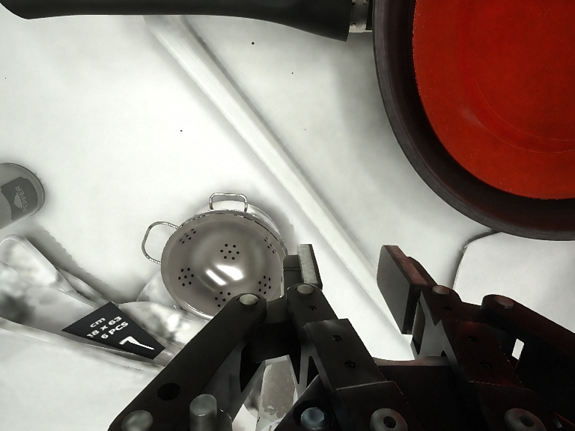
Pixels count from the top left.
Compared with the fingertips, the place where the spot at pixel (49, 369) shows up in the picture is lower.
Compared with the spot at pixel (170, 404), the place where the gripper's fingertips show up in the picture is higher.
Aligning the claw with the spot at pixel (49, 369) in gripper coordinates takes 21.0 cm left and 13.3 cm down.
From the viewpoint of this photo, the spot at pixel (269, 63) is 26.8 cm away.
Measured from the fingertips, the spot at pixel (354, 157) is 15.0 cm away.
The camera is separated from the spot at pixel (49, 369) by 28.6 cm.
